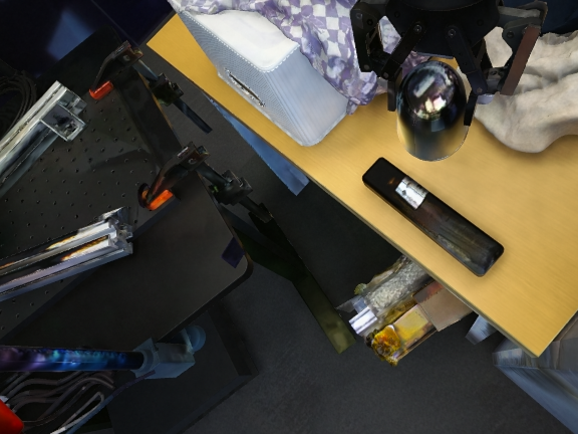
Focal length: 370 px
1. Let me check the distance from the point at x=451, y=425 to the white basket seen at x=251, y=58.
104.8 centimeters.
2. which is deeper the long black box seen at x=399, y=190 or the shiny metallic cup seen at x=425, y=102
The long black box.
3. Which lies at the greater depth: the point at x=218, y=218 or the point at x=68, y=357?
The point at x=218, y=218.
